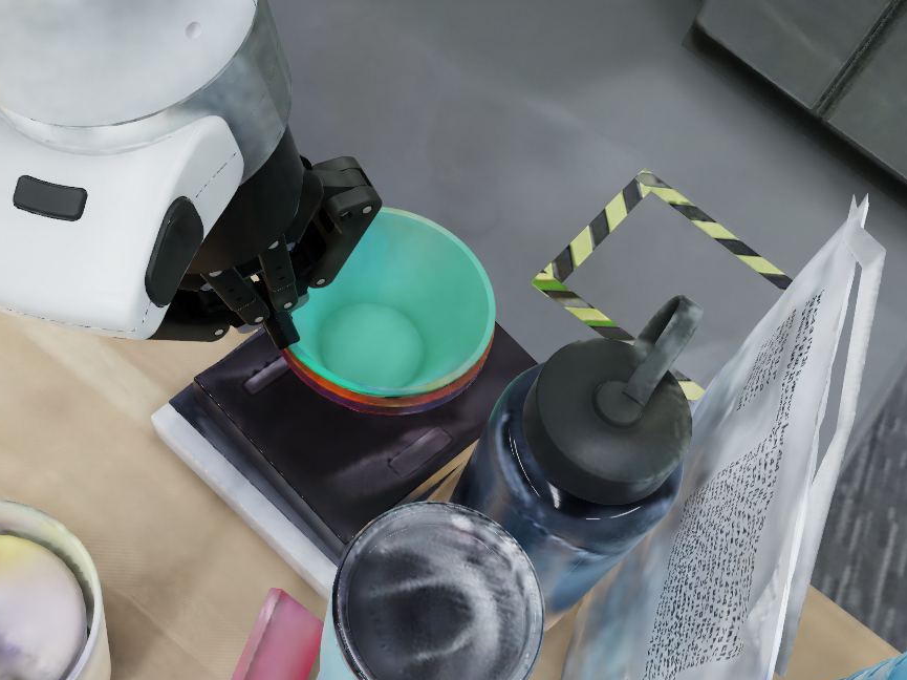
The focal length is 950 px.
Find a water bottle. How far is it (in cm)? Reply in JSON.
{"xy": [620, 441], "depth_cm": 39.2}
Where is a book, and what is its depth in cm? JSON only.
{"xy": [278, 523], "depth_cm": 53.7}
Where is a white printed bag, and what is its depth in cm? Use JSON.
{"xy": [668, 667], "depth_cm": 39.8}
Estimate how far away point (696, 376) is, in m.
2.002
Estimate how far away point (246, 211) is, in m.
0.329
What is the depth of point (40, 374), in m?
0.564
